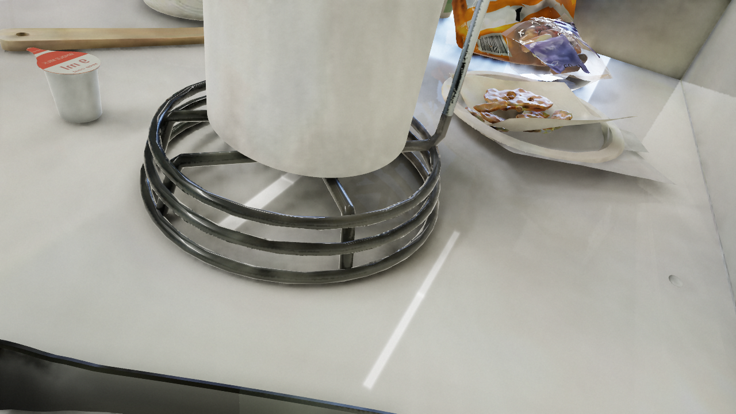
Along the viewing direction, how far away is the brown snack located at (491, 97)?
Looks like 381 mm.

So how far away from us is the snack package located at (542, 50) in this picture?
The snack package located at (542, 50) sits about 459 mm away.

Give an estimate of the distance between the black wire holder located at (346, 246) and the paper plate located at (615, 135).
276 mm

Find the depth of the black wire holder located at (346, 246).
Roughly 202 mm.

does point (118, 349) sit further than 70 mm away from the lens
yes

Tell me which of the small creamer cup located at (78, 78) and point (704, 153) is more distant from the lens.
The farther one is point (704, 153).

Which is further off, point (718, 126) or point (183, 358)?
It's point (718, 126).

